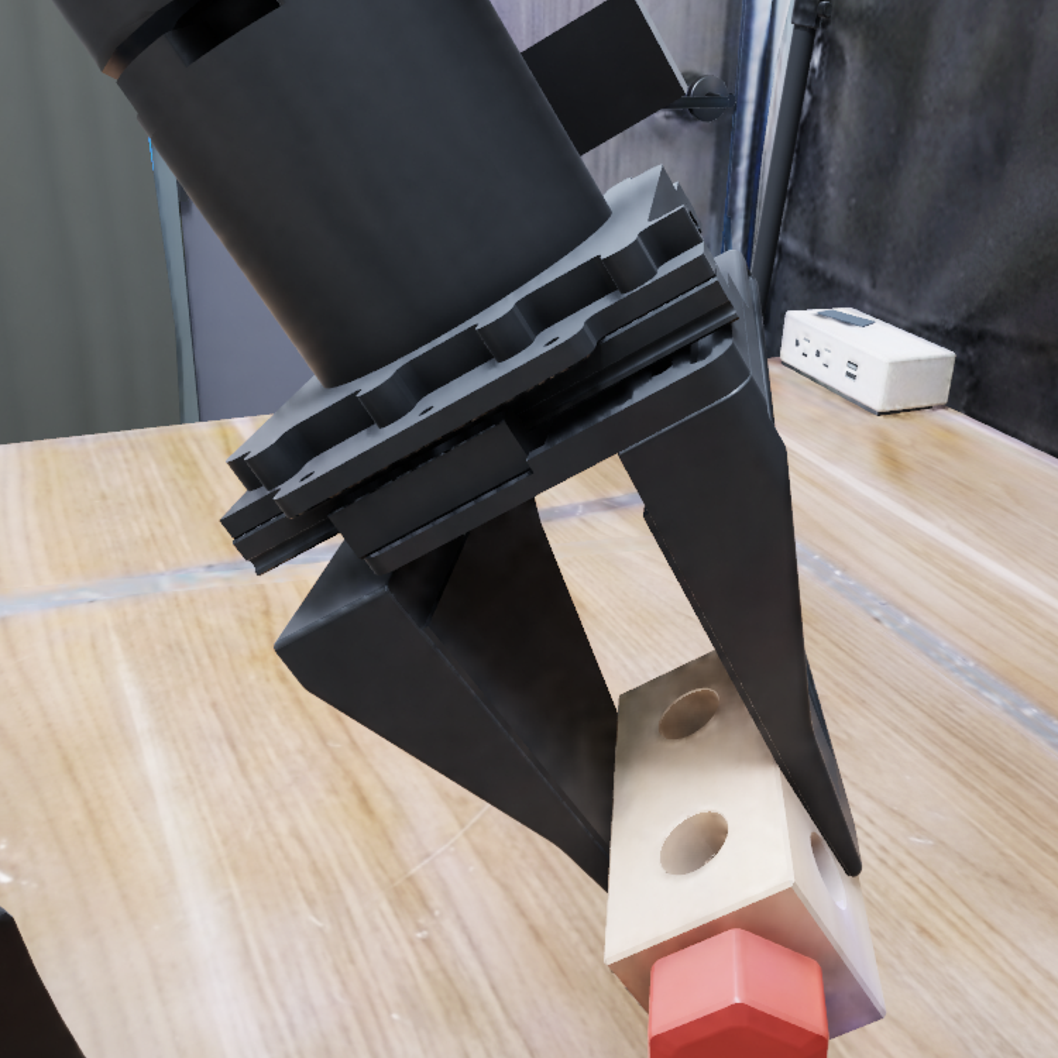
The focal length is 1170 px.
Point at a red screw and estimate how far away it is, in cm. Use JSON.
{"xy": [765, 1037], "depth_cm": 14.8}
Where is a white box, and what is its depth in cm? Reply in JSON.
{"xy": [924, 370], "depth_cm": 91.3}
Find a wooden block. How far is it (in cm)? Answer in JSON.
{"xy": [679, 797], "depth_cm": 18.1}
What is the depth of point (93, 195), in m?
1.73
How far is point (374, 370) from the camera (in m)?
0.18
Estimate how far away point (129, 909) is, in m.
0.40
